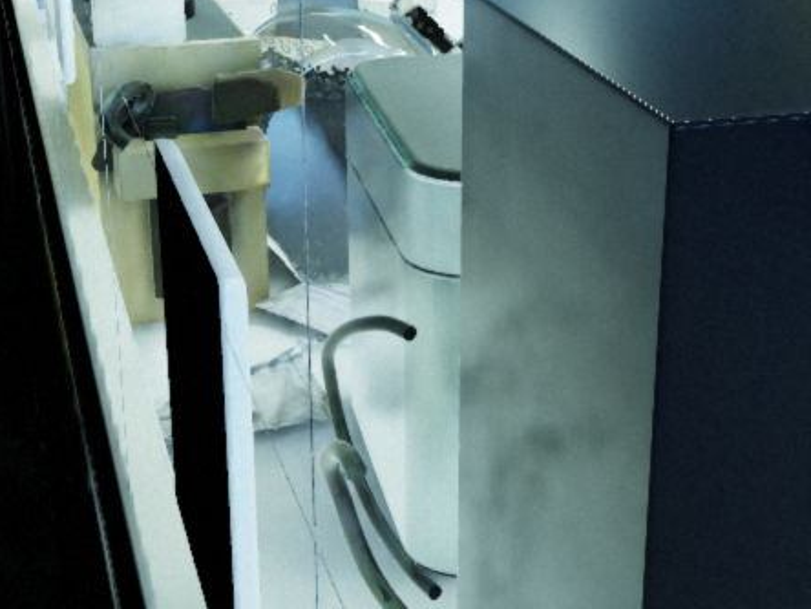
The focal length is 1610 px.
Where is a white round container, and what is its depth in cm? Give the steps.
Location: (139, 26)
Opposite edges: (137, 3), (140, 43)
Size in pixels = sqrt((140 - 137)^2 + (43 - 3)^2) = 40 px
Physical size ≈ 2.7 cm
Distance = focal length * physical size / size in pixels = 1610 * 2.7 / 40 = 108.7 cm
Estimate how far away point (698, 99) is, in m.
0.46
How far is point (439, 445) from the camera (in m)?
0.81
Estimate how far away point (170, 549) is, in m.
0.66
